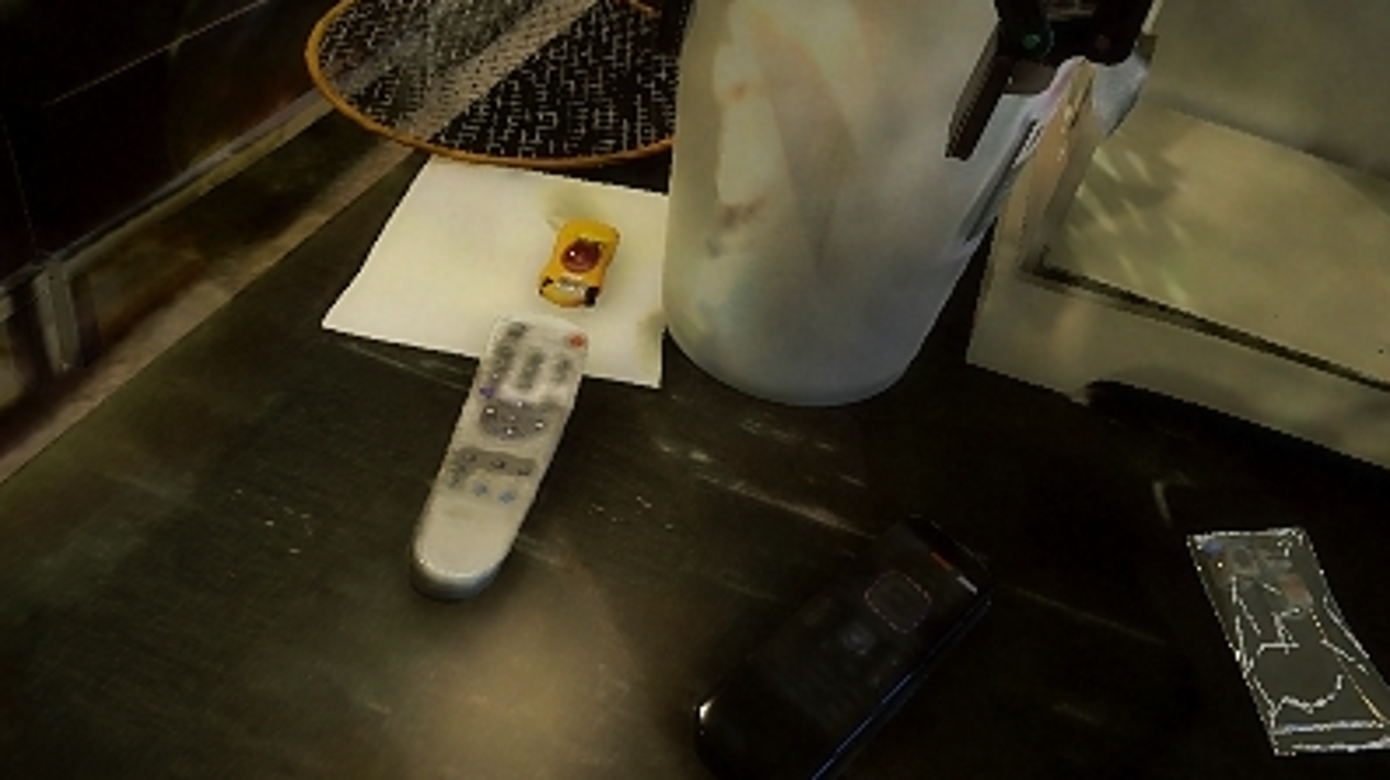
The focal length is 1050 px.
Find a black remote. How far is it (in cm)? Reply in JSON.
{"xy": [810, 666], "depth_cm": 41.4}
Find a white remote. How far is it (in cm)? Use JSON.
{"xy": [540, 372], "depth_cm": 50.1}
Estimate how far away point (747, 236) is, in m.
0.490
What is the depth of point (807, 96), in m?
0.432
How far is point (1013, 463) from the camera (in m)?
0.564
